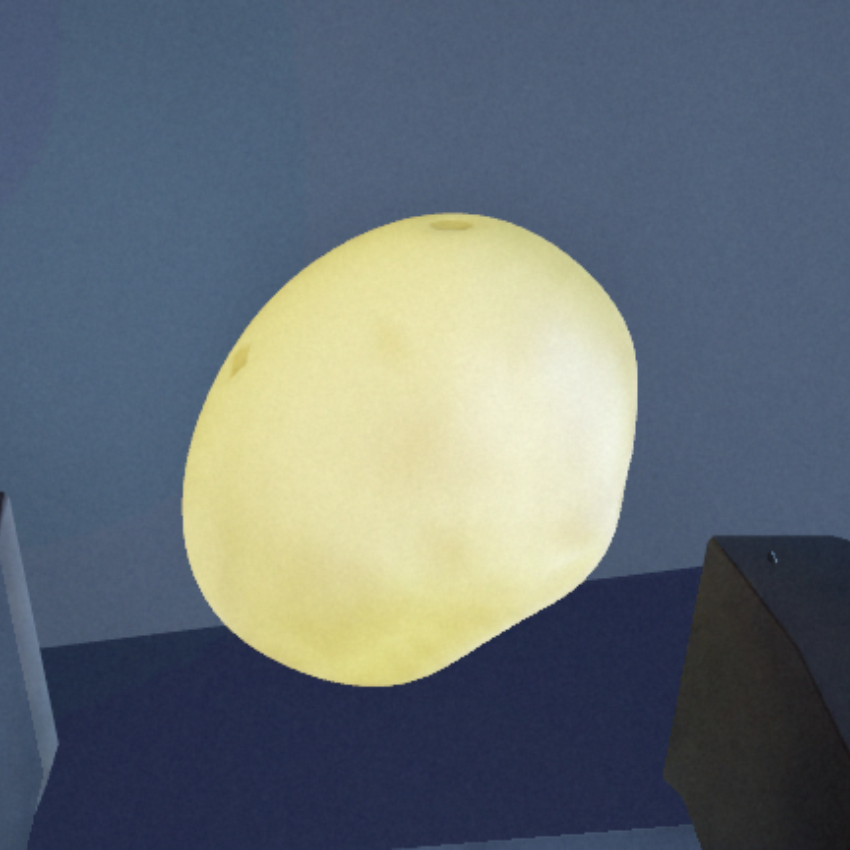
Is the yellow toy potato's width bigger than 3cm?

yep

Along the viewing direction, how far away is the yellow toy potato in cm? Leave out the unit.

8.8

